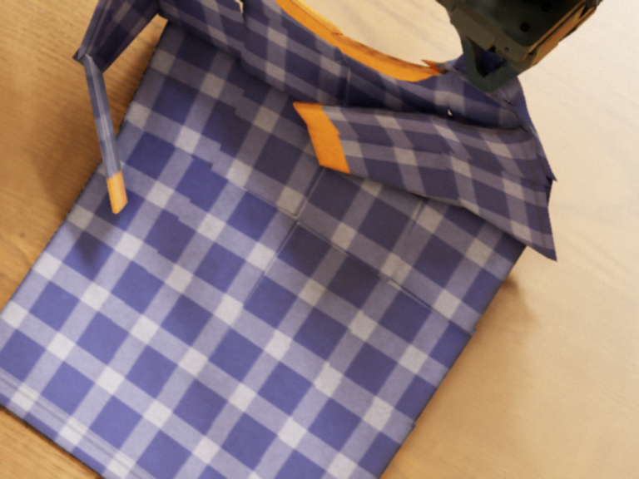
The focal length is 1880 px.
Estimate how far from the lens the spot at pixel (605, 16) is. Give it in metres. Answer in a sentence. Its depth is about 1.26 m.
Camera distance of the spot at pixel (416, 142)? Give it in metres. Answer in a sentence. The depth is 1.17 m.
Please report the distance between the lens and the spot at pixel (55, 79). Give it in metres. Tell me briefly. Depth: 1.29 m.
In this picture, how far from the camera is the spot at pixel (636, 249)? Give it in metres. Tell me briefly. Depth: 1.22 m.
